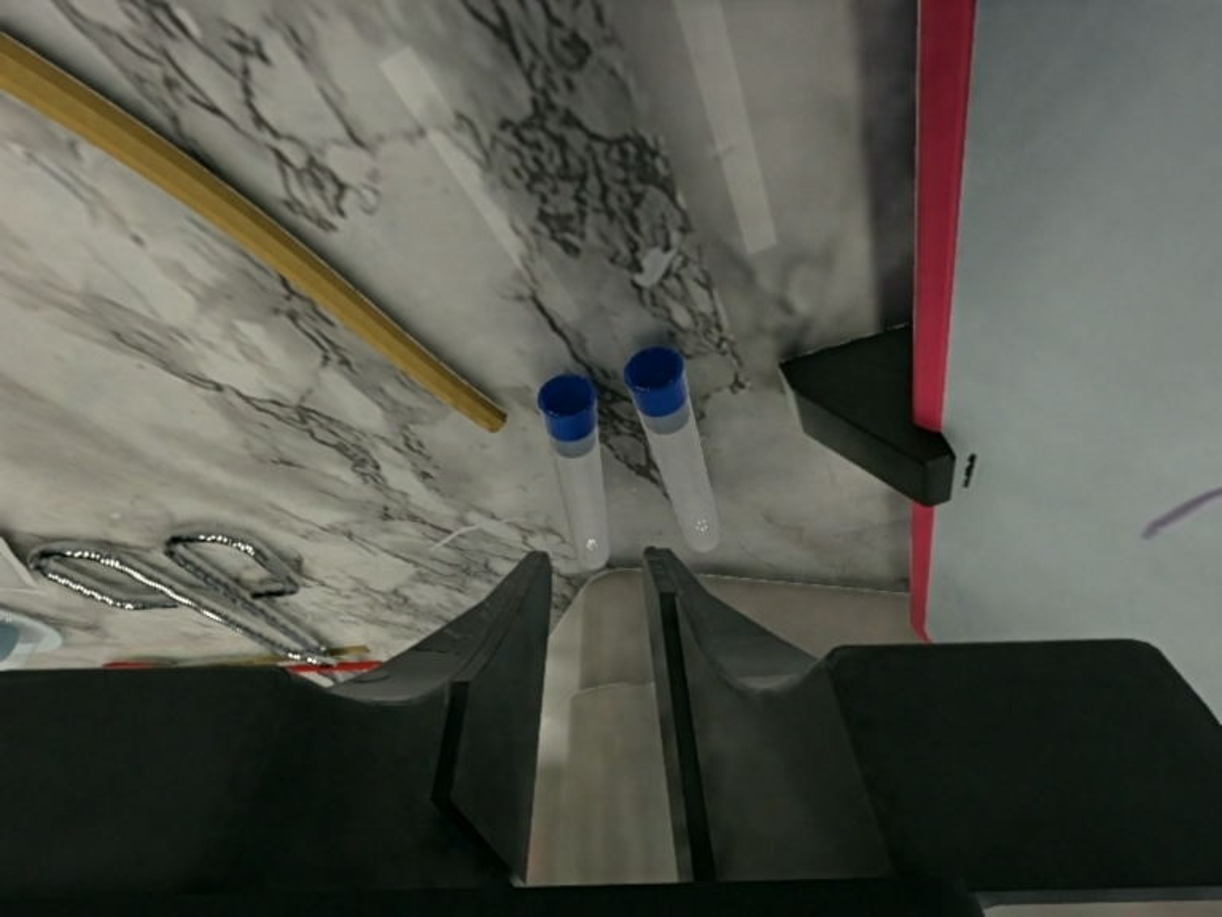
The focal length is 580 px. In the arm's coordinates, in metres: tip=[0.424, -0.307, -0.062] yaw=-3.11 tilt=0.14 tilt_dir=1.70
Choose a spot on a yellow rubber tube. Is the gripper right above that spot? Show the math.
Yellow rubber tube: pixel (112, 123)
Spot straight below the gripper: (599, 485)
Offset right in the image ≈ -0.063 m
Offset up in the image ≈ 0.092 m
Image right, in the arm's axes = (cos(yaw), sin(yaw)) = (cos(-3.11), sin(-3.11)) = (-1.000, -0.032)
Image up, in the arm's axes = (-sin(yaw), cos(yaw)) = (0.032, -1.000)
Move = offset right * image right + offset up * image up = -0.063 * (-1.000, -0.032) + 0.092 * (0.032, -1.000) = (0.066, -0.090) m
Target = tip + move = (0.424, -0.307) + (0.066, -0.090) = (0.490, -0.397) m
Length of the move = sqrt(0.066^2 + (-0.090)^2) = 0.112 m
Lined up (within 0.02 m)? 0.112 >= 0.02, so no
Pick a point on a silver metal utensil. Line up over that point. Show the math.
Silver metal utensil: pixel (148, 575)
Spot straight below the gripper: (599, 485)
Offset right in the image ≈ -0.159 m
Offset up in the image ≈ -0.054 m
Image right, in the arm's axes = (cos(yaw), sin(yaw)) = (cos(-3.11), sin(-3.11)) = (-1.000, -0.032)
Image up, in the arm's axes = (-sin(yaw), cos(yaw)) = (0.032, -1.000)
Move = offset right * image right + offset up * image up = -0.159 * (-1.000, -0.032) + (-0.054) * (0.032, -1.000) = (0.157, 0.059) m
Target = tip + move = (0.424, -0.307) + (0.157, 0.059) = (0.581, -0.248) m
Length of the move = sqrt(0.157^2 + 0.059^2) = 0.168 m
Lined up to begin with (within 0.02 m)? 0.168 >= 0.02, so no
